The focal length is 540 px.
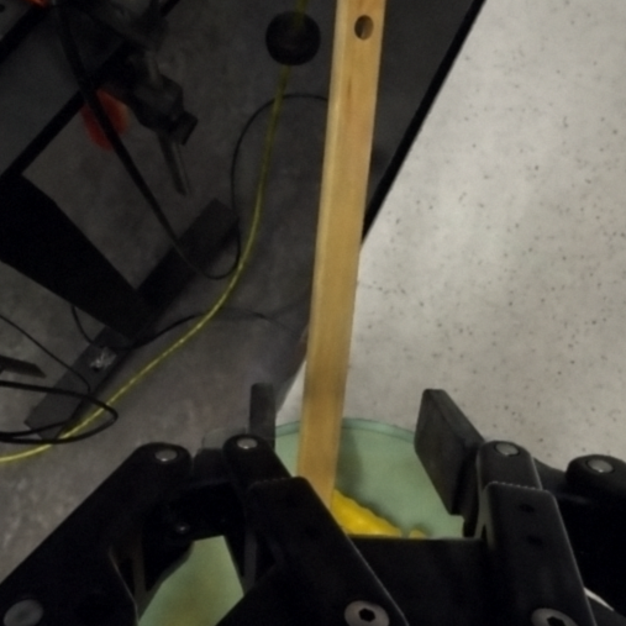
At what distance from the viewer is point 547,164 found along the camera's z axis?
34.4 cm

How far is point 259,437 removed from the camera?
0.12 meters

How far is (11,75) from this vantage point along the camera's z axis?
31.8 cm

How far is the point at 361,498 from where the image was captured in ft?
0.91

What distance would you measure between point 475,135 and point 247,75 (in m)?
1.06

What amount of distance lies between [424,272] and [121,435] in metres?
0.95

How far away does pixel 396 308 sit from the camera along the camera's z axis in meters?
0.32

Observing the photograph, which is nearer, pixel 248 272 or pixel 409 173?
pixel 409 173

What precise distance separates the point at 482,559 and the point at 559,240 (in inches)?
11.00

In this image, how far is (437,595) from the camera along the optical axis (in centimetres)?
8.3

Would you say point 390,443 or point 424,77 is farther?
point 424,77

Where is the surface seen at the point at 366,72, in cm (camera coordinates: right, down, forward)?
(1.4, -6.6, 16.2)

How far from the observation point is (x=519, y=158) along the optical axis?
34.2cm

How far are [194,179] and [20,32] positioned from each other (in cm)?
91.9

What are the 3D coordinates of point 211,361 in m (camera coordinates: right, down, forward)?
(-0.223, 0.106, 1.151)

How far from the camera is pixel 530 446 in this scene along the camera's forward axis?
1.021ft

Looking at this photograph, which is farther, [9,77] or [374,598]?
[9,77]
